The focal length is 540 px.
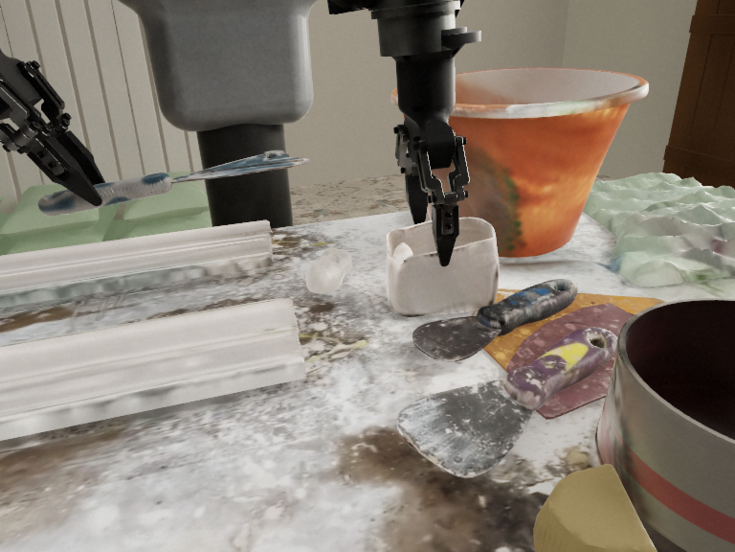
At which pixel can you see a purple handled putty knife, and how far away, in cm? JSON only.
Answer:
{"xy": [490, 431], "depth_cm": 36.2}

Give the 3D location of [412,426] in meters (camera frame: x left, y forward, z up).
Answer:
(-0.030, 0.363, -0.102)

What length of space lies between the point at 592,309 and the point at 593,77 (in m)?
0.339

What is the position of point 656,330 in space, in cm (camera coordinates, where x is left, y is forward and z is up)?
(-20.4, 38.2, -3.8)

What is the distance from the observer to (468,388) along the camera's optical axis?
1.300 ft

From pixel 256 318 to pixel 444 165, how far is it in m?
0.208

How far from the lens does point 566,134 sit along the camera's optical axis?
54.2 centimetres

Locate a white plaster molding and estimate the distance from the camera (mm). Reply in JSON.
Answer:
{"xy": [224, 343], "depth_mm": 438}

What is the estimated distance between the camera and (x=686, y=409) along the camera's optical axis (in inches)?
15.30

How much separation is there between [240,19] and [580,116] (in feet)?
1.434

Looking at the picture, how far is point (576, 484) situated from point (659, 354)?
0.160 metres

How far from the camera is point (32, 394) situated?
396mm

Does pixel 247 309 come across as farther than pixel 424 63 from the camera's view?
Yes

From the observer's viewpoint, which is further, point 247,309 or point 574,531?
point 247,309

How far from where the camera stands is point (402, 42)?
41.5 centimetres

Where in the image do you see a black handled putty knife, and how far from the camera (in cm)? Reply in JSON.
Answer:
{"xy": [531, 310], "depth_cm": 49.3}

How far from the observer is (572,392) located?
0.410 metres

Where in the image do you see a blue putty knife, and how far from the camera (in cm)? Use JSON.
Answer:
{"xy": [128, 191], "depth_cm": 44.5}

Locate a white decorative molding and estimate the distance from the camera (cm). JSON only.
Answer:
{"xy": [37, 267], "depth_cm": 60.1}

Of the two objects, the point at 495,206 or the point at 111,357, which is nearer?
the point at 111,357

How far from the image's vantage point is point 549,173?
0.571 meters

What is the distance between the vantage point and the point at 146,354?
429mm
